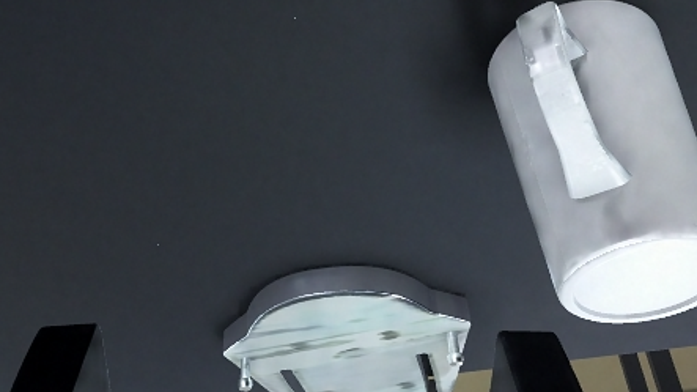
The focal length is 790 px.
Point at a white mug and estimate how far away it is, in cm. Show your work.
Location: (548, 90)
Edges: (557, 6), (661, 317)
Size in pixels = sqrt((661 - 557)^2 + (317 - 6)^2) = 328 px
True size: about 14.0 cm
Distance = focal length * true size / size in pixels = 790 * 14.0 / 328 = 33.7 cm
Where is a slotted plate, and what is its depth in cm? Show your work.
Location: (320, 331)
Edges: (223, 352), (462, 352)
Size in pixels = 462 - 223 = 239 px
True size: about 17.9 cm
Distance = focal length * true size / size in pixels = 790 * 17.9 / 239 = 59.2 cm
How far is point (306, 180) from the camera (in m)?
0.471
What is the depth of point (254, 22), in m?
0.374
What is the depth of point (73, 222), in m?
0.501
